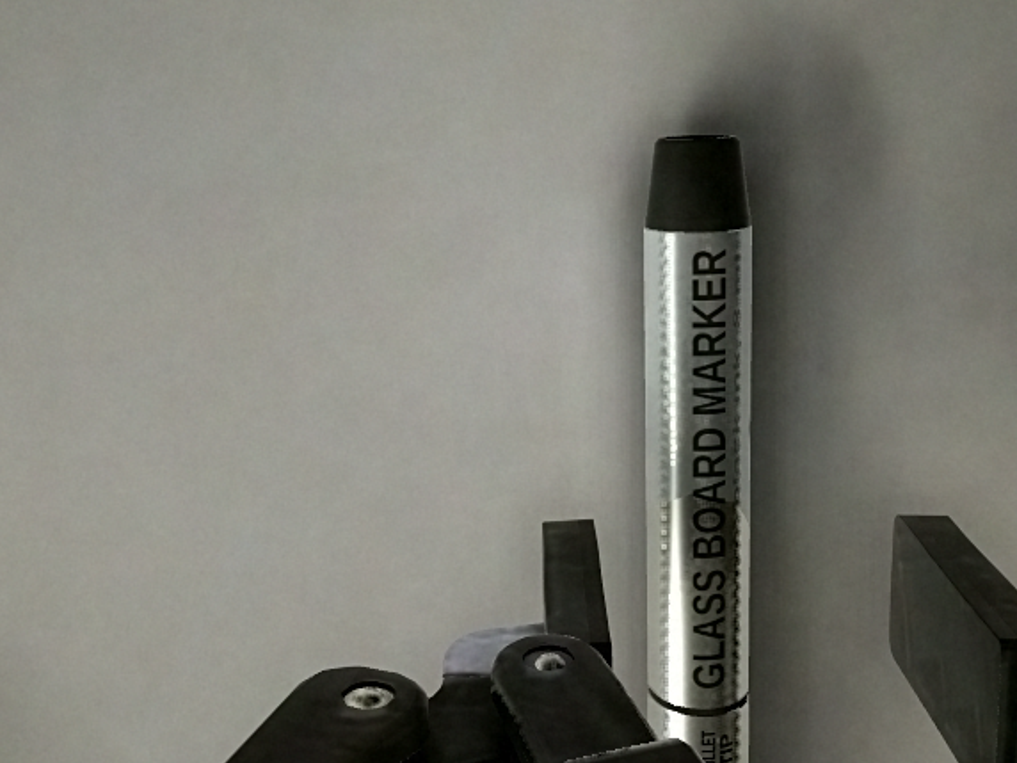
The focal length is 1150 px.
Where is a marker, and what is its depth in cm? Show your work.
Pixel: (683, 623)
Edge pixels: (645, 462), (749, 462)
Apparent size = 749 − 645 = 104 px
True size ≈ 1.5 cm
Distance = focal length × true size ÷ apparent size = 1150 × 1.5 ÷ 104 = 16.6 cm
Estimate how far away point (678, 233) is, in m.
0.159
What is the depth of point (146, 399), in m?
0.180
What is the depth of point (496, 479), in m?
0.183
